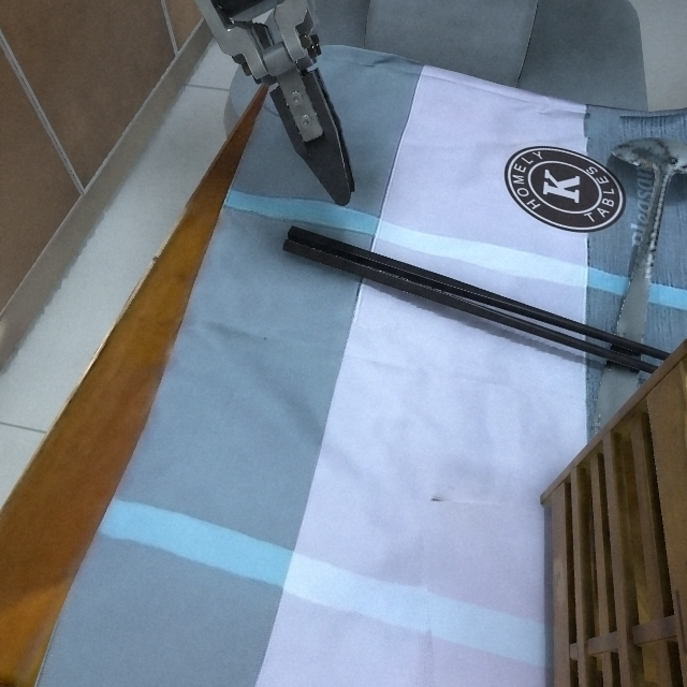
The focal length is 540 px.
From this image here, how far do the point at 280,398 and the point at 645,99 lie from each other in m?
0.722

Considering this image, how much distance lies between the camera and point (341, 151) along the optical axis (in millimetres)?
253

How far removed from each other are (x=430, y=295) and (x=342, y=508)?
128 mm

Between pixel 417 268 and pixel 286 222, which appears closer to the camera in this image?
pixel 417 268

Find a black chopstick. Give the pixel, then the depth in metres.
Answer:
(627,360), 0.286 metres

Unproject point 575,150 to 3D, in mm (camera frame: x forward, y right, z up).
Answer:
(396, 170, 141)

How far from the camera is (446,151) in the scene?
375 millimetres

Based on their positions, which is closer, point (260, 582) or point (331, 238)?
point (260, 582)

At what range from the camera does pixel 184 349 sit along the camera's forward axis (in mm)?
285

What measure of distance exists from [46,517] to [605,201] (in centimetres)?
38.1

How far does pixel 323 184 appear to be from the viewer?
258mm

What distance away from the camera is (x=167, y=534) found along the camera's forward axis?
0.756ft

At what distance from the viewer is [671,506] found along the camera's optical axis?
14.4cm

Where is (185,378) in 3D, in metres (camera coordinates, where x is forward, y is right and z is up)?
(0.274, -0.080, -0.018)

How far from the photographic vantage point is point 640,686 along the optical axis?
14.8 centimetres

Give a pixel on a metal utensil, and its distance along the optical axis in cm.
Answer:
(631, 316), 30.4 cm

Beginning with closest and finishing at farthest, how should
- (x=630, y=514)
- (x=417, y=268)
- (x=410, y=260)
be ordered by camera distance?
(x=630, y=514), (x=417, y=268), (x=410, y=260)

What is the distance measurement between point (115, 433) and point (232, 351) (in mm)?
71

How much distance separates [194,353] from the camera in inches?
11.13
